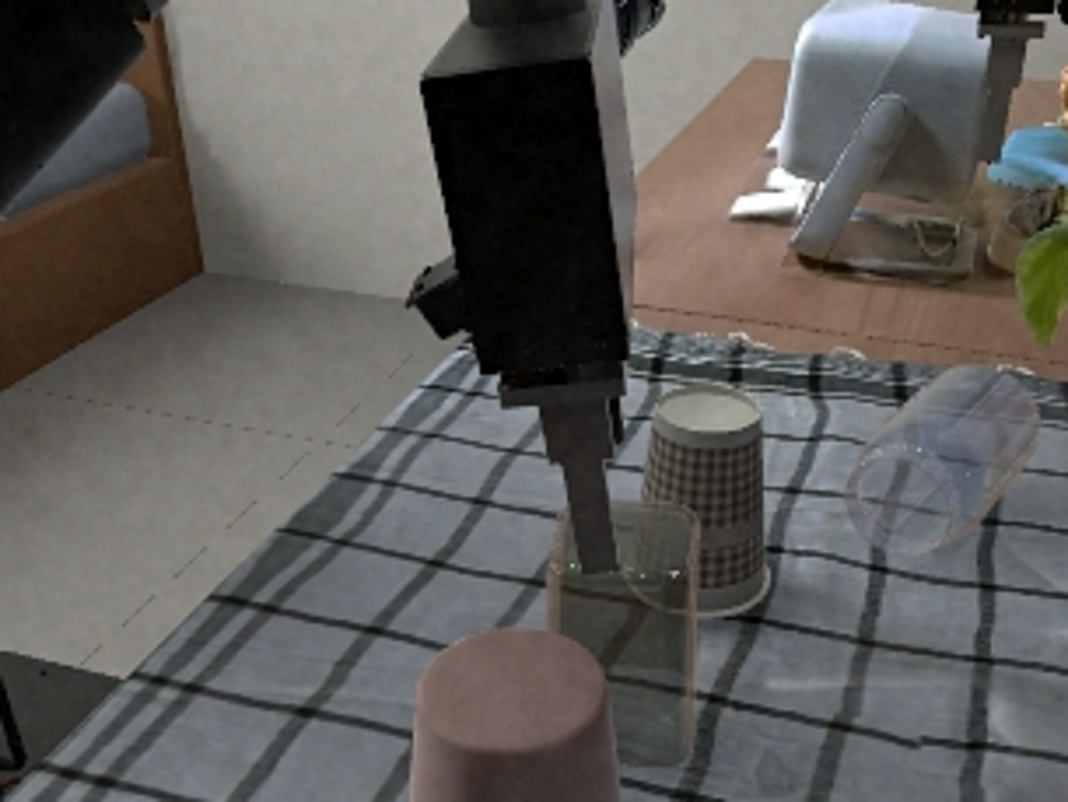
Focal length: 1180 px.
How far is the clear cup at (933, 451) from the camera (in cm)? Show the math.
Real span ≈ 6.7 cm
Opposite edges: (895, 413), (990, 508)
Span in pixels = √((990 − 895)² + (508 − 413)²) = 134 px
Depth = focal length × real span / span in pixels = 1180 × 6.7 / 134 = 59.0 cm
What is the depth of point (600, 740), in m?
0.353
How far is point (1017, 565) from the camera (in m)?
0.610
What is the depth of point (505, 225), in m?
0.312
